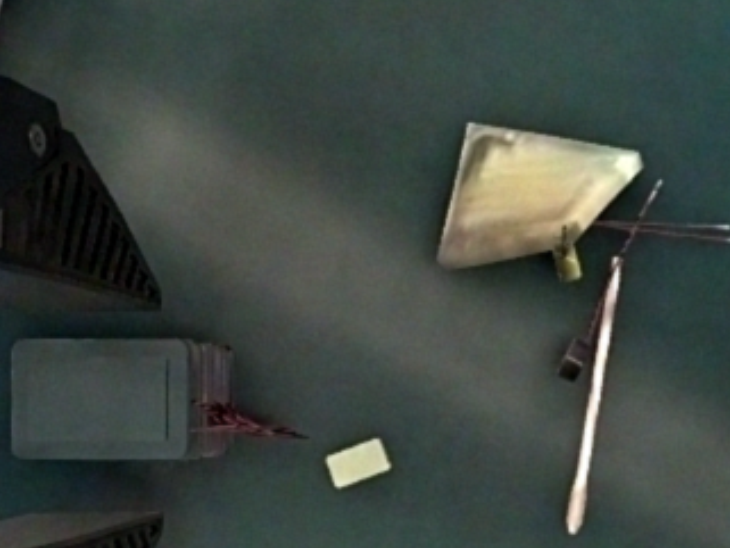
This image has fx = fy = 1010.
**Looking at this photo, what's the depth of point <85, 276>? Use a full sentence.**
The estimated depth of point <85, 276> from the camera is 0.179 m.

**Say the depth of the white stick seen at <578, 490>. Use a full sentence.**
The photo places the white stick seen at <578, 490> at a depth of 0.212 m.

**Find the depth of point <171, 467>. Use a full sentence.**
The photo places point <171, 467> at a depth of 0.233 m.

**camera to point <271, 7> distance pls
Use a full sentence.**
From the lens, point <271, 7> is about 0.242 m away.

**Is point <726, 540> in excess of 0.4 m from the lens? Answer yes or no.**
No

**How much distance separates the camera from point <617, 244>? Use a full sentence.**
Point <617, 244> lies at roughly 0.221 m from the camera.

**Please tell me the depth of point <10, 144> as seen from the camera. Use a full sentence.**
Relative to the camera, point <10, 144> sits at a depth of 0.159 m.

